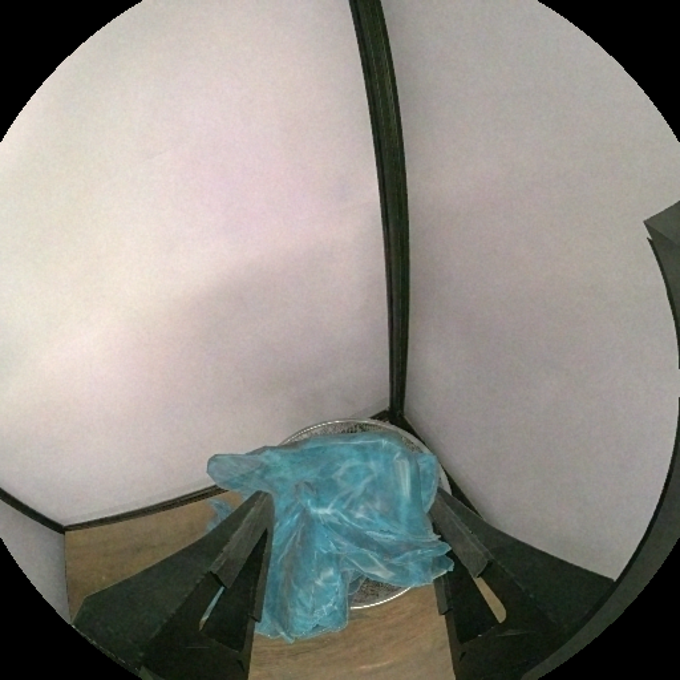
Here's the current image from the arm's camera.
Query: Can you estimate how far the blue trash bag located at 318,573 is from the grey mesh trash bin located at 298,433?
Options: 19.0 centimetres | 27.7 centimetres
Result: 27.7 centimetres
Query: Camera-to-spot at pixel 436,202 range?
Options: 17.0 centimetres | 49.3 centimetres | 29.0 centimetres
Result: 29.0 centimetres
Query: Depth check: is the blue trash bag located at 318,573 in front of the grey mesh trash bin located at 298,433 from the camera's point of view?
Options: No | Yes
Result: Yes
